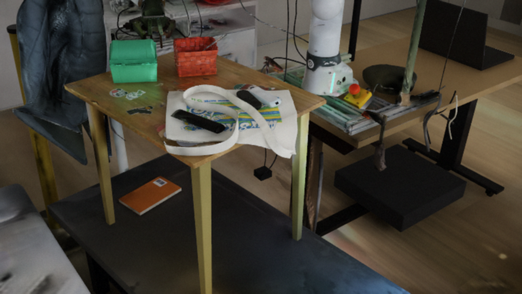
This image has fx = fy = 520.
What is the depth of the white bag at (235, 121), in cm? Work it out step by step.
Actual size ≈ 34.3 cm
Opposite edges: (165, 119), (296, 123)
Apparent size = √((296 − 165)² + (123 − 119)²) = 131 px
Depth = focal length × actual size ÷ apparent size = 520 × 34.3 ÷ 131 = 136.2 cm
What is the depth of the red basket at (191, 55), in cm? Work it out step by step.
Actual size ≈ 13.1 cm
Opposite edges: (174, 57), (216, 54)
Apparent size = √((216 − 174)² + (57 − 54)²) = 42 px
Depth = focal length × actual size ÷ apparent size = 520 × 13.1 ÷ 42 = 162.2 cm
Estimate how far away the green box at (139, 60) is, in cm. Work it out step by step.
Actual size ≈ 13.6 cm
Opposite edges: (109, 61), (156, 60)
Apparent size = √((156 − 109)² + (61 − 60)²) = 47 px
Depth = focal length × actual size ÷ apparent size = 520 × 13.6 ÷ 47 = 150.5 cm
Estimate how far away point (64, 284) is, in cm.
157.1
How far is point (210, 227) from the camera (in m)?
1.39
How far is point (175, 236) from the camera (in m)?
1.78
